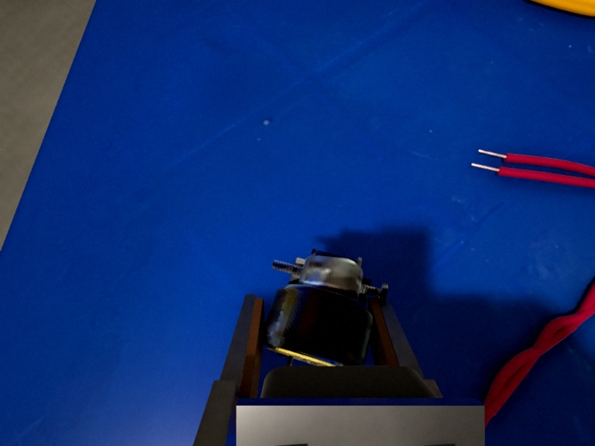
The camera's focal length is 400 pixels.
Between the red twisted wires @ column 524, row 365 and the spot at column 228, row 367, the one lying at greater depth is the red twisted wires @ column 524, row 365.
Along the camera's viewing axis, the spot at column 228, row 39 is 27.2 cm out.
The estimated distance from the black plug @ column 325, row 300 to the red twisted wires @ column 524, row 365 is 12.4 cm.
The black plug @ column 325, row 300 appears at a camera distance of 12.9 cm.
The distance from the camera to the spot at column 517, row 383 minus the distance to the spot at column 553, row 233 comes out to -3.5 cm.
